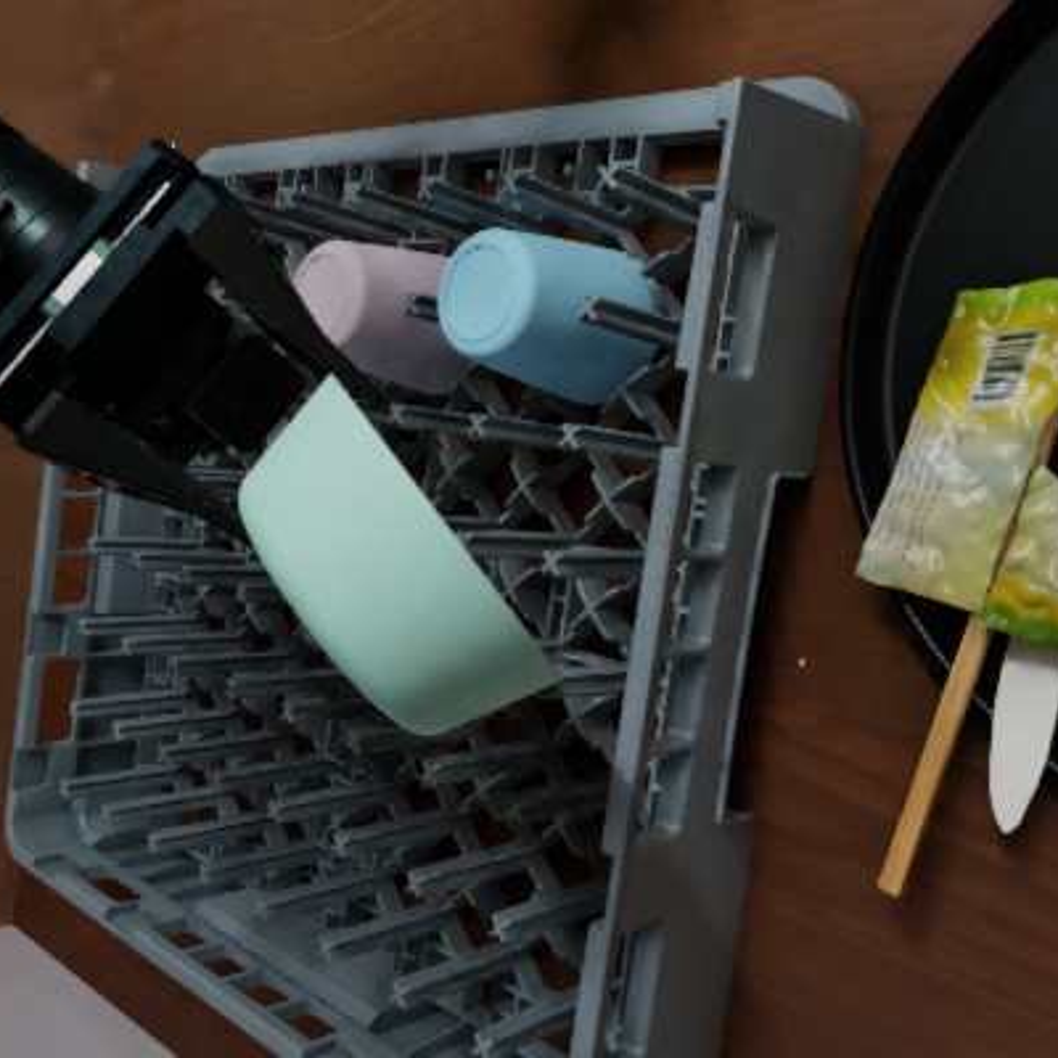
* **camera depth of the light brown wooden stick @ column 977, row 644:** 42.1cm
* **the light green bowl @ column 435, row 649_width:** 4.9cm
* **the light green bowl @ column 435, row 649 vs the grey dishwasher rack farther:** The grey dishwasher rack
